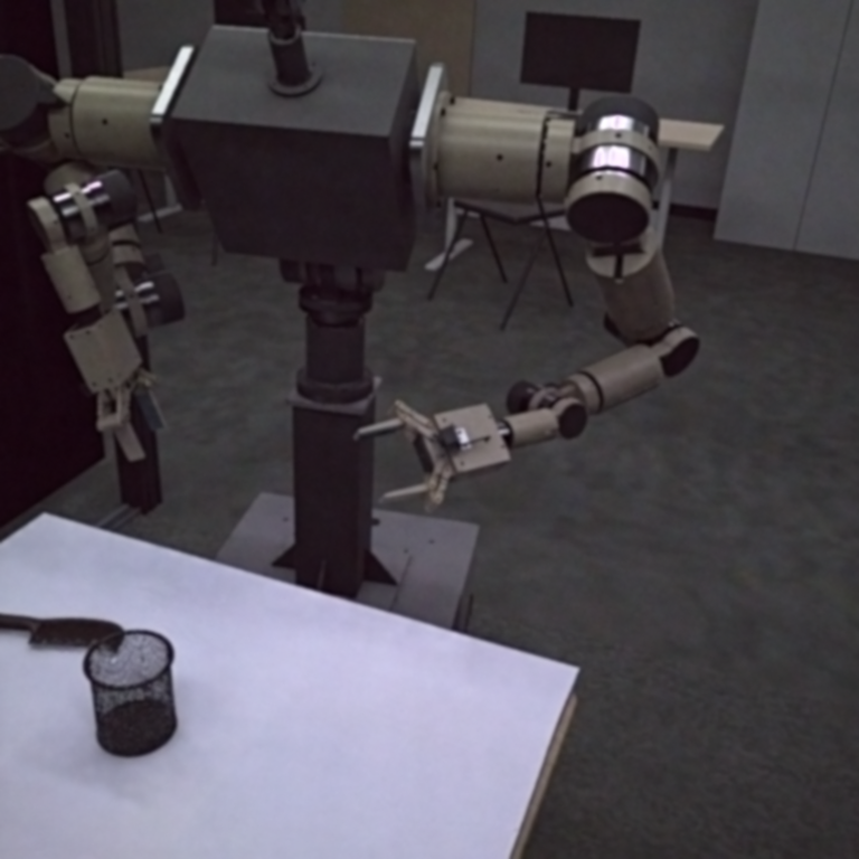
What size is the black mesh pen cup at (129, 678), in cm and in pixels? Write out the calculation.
Real span: about 12.9 cm
Endpoints: (127, 629), (133, 757)
Apparent span = sqrt((133 - 127)^2 + (757 - 629)^2) = 128 px
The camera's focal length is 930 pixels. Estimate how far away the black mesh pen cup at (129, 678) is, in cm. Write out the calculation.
Distance = focal length * real span / apparent span = 930 * 12.9 / 128 = 93.7 cm
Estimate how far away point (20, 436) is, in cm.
229.9
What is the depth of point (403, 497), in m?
1.12
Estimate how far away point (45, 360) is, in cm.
233.7
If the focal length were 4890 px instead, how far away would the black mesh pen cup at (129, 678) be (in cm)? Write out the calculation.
Distance = focal length * real span / apparent span = 4890 * 12.9 / 128 = 492.8 cm
